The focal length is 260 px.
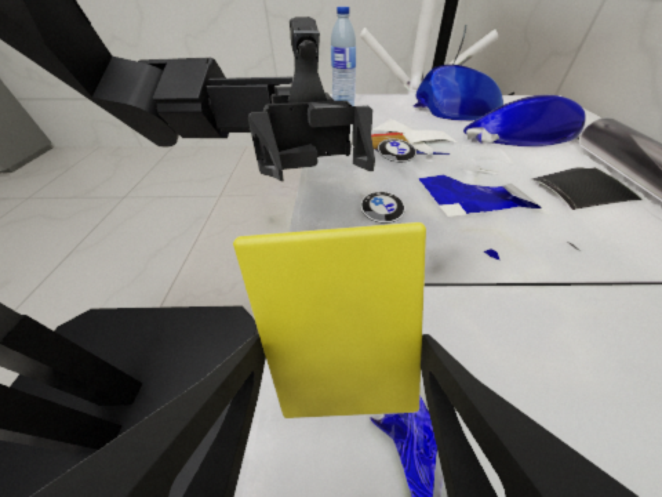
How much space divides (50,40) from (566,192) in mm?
777

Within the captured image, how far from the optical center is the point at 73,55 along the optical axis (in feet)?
1.26

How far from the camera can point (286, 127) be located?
0.32m

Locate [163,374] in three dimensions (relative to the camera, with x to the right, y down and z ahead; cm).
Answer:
(-44.4, 33.9, 73.9)

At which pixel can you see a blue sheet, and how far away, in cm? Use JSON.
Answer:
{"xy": [446, 199], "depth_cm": 44.7}

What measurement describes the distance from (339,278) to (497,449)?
0.06 metres

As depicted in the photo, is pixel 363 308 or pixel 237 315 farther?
pixel 237 315

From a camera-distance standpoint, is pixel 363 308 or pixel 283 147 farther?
pixel 283 147

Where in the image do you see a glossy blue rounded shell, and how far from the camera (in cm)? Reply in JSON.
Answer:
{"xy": [447, 95], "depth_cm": 68.9}

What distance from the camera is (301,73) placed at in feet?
0.95

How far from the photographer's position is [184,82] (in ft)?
1.40

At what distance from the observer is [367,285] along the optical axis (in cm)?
10.0

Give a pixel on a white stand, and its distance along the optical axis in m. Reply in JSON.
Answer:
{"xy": [422, 31], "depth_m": 0.780}

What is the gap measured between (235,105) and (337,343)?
0.44m

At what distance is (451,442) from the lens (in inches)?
3.55

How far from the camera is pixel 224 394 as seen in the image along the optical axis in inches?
3.32

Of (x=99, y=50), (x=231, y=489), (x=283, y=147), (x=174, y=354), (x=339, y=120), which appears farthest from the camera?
(x=174, y=354)

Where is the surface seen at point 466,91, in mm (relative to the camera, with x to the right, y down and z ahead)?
(363, -414, 676)

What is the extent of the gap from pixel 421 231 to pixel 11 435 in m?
0.76

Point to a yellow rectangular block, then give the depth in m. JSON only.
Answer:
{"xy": [344, 291], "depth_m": 0.102}

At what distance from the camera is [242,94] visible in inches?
16.33
